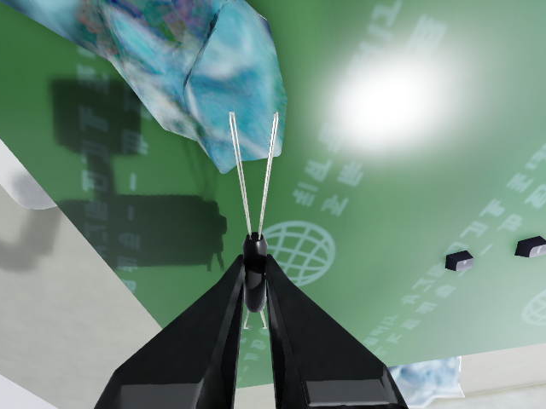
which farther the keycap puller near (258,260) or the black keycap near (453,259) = black keycap
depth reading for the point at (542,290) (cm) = 22.9
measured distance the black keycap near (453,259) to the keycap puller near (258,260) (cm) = 20.0
